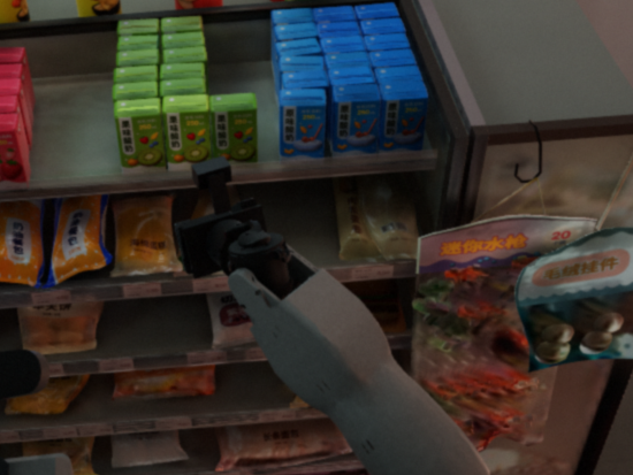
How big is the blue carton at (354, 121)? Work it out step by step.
Actual size ≈ 10.4 cm
Edges: (353, 155), (356, 85)
Size in the image = √((356 − 353)² + (155 − 85)²) = 70 px
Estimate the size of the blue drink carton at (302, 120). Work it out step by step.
Actual size ≈ 10.3 cm
Edges: (302, 88), (303, 158)
Size in the image = √((303 − 302)² + (158 − 88)²) = 70 px
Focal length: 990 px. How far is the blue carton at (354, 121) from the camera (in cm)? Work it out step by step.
Distance from the camera = focal length × actual size ÷ size in the image = 990 × 10.4 ÷ 70 = 147.1 cm
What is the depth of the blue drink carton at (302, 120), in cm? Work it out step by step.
Distance from the camera = focal length × actual size ÷ size in the image = 990 × 10.3 ÷ 70 = 145.7 cm
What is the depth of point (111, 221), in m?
1.602
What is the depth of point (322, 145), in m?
1.408
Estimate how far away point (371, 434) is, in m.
1.021
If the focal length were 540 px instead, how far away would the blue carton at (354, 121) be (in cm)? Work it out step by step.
Distance from the camera = focal length × actual size ÷ size in the image = 540 × 10.4 ÷ 70 = 80.2 cm
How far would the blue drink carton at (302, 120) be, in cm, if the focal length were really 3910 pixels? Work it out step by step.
Distance from the camera = focal length × actual size ÷ size in the image = 3910 × 10.3 ÷ 70 = 575.3 cm
